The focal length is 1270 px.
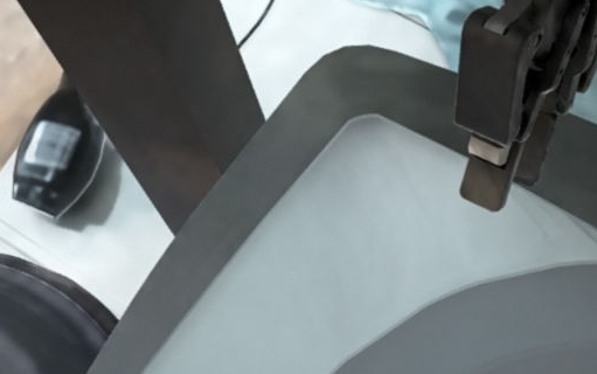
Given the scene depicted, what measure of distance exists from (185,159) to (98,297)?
0.553 m

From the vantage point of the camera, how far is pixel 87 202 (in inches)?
73.29

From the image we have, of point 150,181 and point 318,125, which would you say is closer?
point 318,125

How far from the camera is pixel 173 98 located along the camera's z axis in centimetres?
116.4

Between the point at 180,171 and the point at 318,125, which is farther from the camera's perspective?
the point at 180,171

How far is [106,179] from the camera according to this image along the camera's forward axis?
1871 mm

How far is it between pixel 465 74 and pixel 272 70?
4.533ft

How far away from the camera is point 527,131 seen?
0.559 meters

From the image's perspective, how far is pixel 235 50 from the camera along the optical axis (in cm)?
129.0

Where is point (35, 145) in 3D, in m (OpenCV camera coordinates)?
(-0.368, -0.058, 1.780)

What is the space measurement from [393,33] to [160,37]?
0.873 m

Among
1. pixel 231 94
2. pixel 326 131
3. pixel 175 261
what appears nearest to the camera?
pixel 175 261

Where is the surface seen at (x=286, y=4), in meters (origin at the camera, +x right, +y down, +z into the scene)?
(-0.018, -0.280, 1.940)

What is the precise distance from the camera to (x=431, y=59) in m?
1.872

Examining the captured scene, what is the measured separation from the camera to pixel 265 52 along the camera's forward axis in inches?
75.36

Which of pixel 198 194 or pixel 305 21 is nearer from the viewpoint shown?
pixel 198 194

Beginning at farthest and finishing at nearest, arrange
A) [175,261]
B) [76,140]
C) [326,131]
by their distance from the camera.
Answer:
1. [76,140]
2. [326,131]
3. [175,261]

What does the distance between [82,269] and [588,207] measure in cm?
118.6

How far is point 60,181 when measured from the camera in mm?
1778

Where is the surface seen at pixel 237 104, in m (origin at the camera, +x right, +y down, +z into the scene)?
(-0.064, -0.087, 1.335)

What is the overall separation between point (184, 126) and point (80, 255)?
661 mm

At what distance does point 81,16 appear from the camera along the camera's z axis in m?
1.048

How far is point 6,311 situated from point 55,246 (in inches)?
26.39
